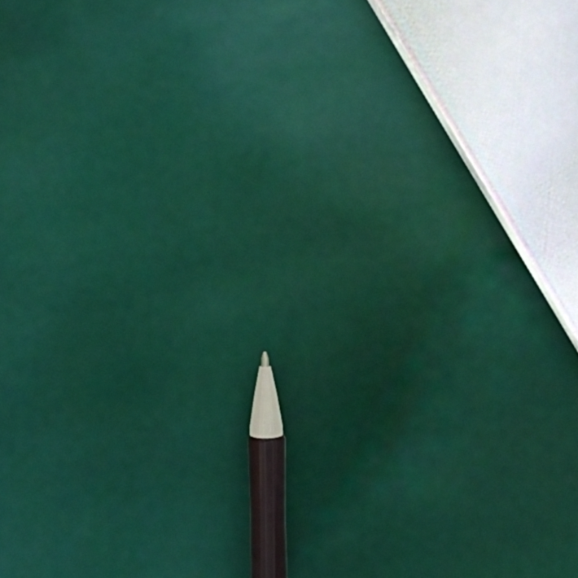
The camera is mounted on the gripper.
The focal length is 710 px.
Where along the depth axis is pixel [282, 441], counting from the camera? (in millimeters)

The camera is 167 mm from pixel [282, 441].

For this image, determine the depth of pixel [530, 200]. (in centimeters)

Roughly 17.3 cm from the viewpoint.

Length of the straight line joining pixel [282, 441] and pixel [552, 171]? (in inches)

Estimated: 3.5 in.

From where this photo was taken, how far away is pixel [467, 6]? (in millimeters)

Its depth is about 171 mm.

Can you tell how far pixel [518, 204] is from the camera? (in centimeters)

17.3 cm from the camera.

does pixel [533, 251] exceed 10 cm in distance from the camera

Yes.

